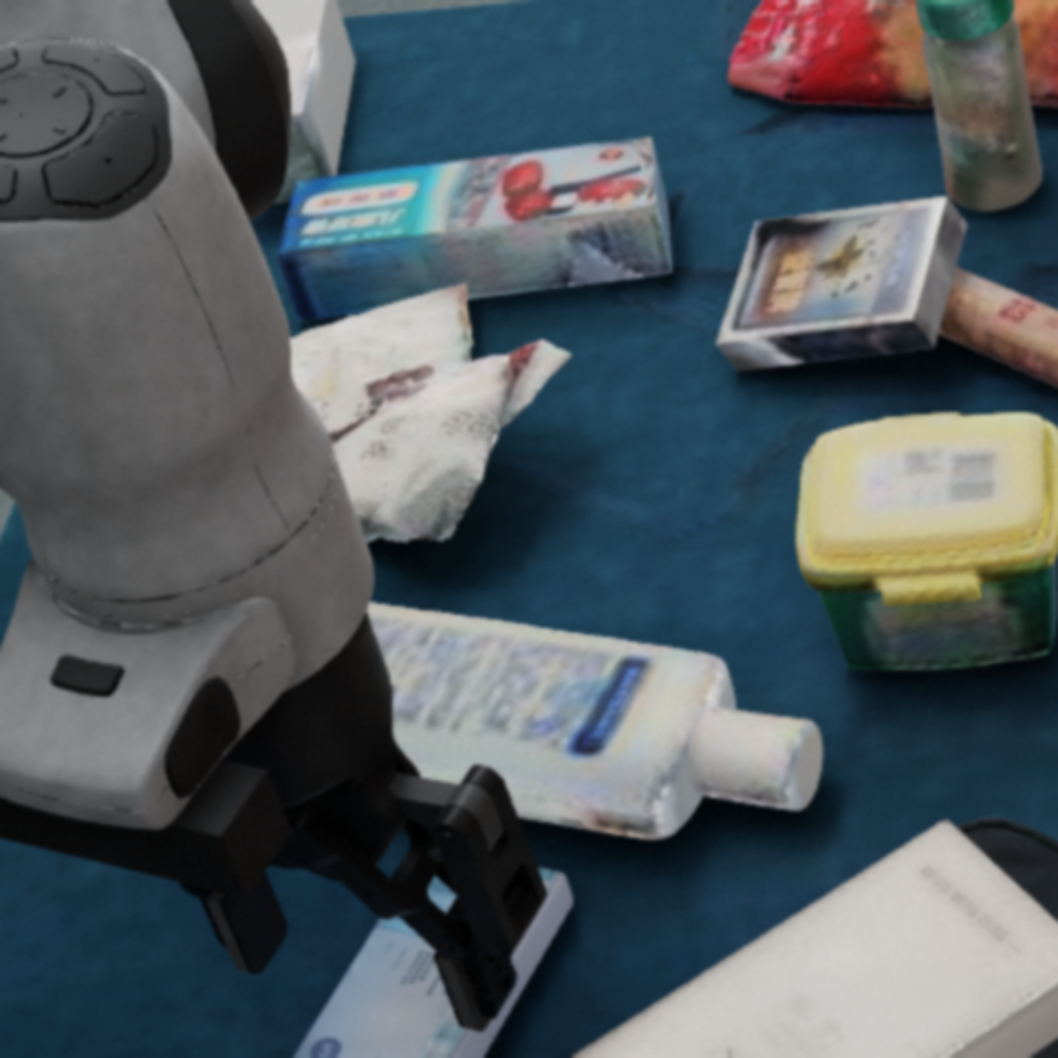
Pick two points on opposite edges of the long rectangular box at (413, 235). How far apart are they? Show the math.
Physical size ≈ 16.4 cm
Opposite edges: (275, 253), (667, 204)
Size in the image = √((667 − 275)² + (253 − 204)²) = 395 px
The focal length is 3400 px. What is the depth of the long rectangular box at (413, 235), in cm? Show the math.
Depth = focal length × physical size ÷ size in the image = 3400 × 16.4 ÷ 395 = 141.2 cm
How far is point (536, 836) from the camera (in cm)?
117.0
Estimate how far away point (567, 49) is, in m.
1.533
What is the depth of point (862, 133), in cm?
143.9
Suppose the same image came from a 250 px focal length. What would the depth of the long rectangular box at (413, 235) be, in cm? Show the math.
Depth = focal length × physical size ÷ size in the image = 250 × 16.4 ÷ 395 = 10.4 cm
